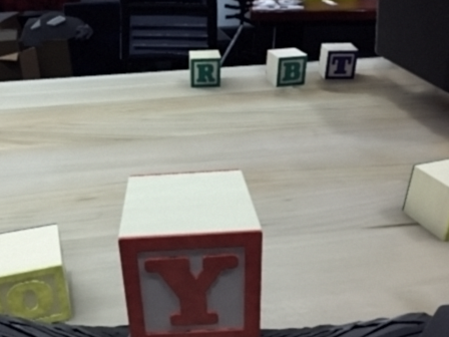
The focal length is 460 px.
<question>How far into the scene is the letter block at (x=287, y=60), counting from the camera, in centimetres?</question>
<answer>~44.1 cm</answer>
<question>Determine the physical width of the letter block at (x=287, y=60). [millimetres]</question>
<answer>~39 mm</answer>
